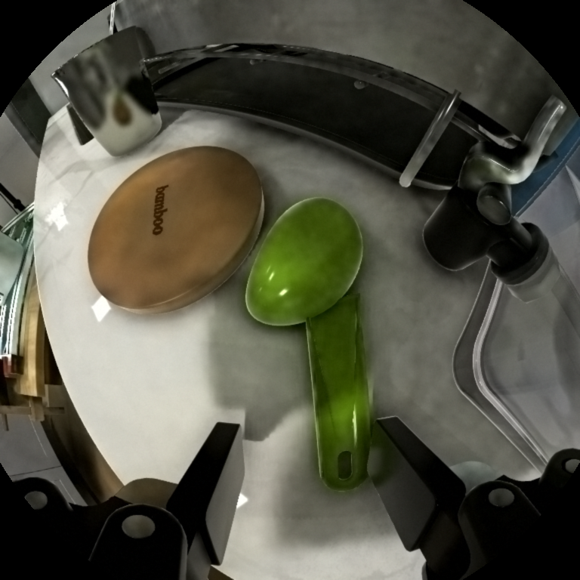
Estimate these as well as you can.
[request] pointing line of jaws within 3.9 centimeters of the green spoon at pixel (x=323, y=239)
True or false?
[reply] false
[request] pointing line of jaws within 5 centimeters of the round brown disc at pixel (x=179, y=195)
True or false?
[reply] false
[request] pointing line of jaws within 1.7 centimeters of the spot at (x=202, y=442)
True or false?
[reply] false
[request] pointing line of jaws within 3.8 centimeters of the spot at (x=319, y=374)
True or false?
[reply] true
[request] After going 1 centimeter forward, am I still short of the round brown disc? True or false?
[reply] true
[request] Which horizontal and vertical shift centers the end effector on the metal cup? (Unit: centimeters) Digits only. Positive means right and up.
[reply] [-12.5, +17.1]
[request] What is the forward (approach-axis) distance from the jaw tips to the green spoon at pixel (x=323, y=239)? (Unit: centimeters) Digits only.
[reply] 1.2
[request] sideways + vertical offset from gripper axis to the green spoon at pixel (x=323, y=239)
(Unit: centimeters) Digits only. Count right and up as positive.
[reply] [+0.6, +6.6]
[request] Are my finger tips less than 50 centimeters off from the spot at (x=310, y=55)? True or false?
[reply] true
